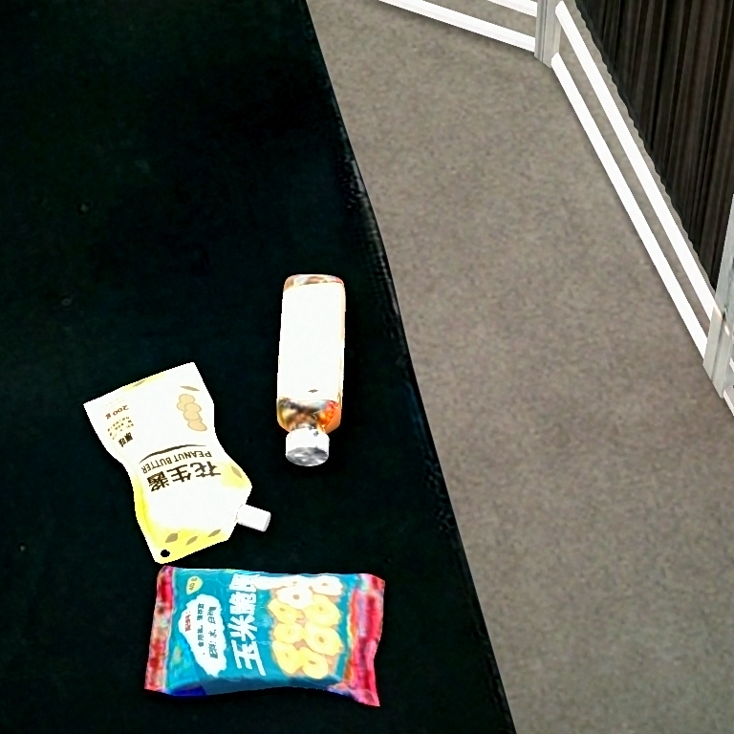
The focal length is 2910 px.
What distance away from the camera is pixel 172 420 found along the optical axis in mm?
2716

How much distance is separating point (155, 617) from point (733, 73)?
965 mm

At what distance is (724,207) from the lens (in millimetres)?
3340

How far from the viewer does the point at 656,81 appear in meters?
3.432

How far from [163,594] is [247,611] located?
0.276 ft

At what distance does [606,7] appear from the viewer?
3.530 metres

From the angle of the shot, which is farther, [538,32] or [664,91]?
[538,32]

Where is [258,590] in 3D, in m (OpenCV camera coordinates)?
(-0.097, 0.200, 2.610)

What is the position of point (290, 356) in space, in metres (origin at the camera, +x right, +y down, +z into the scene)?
(-0.072, -0.010, 2.706)

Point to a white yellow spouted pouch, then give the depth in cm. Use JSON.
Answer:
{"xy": [165, 450], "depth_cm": 269.9}

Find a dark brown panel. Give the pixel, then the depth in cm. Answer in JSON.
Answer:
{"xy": [689, 43], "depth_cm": 327.0}

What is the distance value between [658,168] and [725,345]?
23.4cm

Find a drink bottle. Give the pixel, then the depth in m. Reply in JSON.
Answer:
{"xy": [313, 404], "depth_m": 2.681}

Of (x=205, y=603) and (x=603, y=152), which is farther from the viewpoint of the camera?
(x=603, y=152)

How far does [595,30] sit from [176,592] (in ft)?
4.057

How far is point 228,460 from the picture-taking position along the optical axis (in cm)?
270.8

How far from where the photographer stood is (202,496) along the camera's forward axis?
2678 millimetres

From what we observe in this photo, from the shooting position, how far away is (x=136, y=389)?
8.980 ft

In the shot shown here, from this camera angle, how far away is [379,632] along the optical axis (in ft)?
8.619

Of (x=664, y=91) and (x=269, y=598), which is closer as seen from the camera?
(x=269, y=598)
